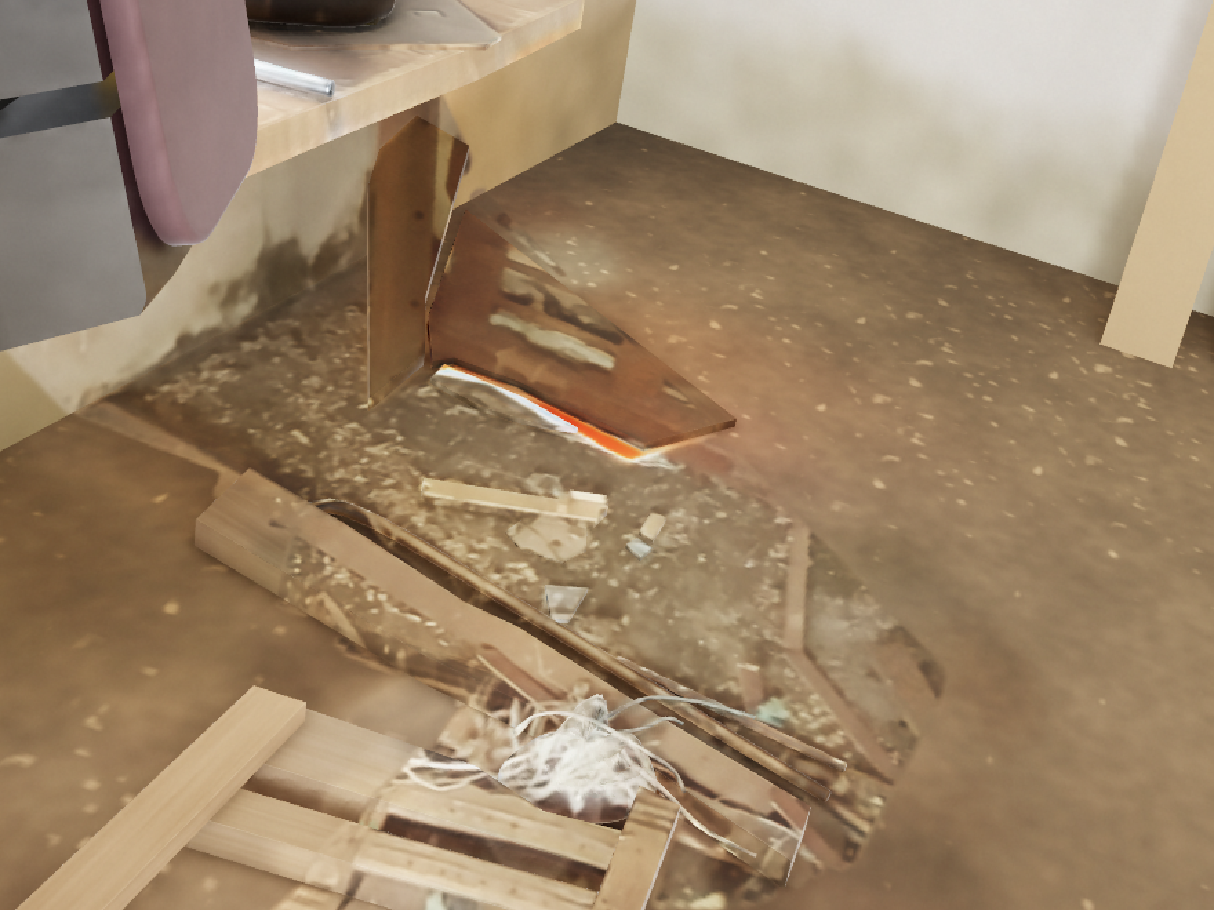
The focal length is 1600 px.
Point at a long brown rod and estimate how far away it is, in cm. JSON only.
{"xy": [400, 534], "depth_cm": 188.9}
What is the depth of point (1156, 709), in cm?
190.8
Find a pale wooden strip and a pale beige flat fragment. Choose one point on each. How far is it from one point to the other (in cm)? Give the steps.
Pale wooden strip: at (578, 506), depth ≈ 202.1 cm
Pale beige flat fragment: at (533, 537), depth ≈ 195.8 cm
Gap in the image plane ≈ 5.5 cm
Depth gap = 202.1 - 195.8 = 6.3 cm
Total distance = √(gap in the image plane² + depth gap²) = √(5.5² + 6.3²) = 8.4 cm
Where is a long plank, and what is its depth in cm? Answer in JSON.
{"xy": [280, 553], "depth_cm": 177.7}
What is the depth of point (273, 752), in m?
1.501
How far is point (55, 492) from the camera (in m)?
1.851
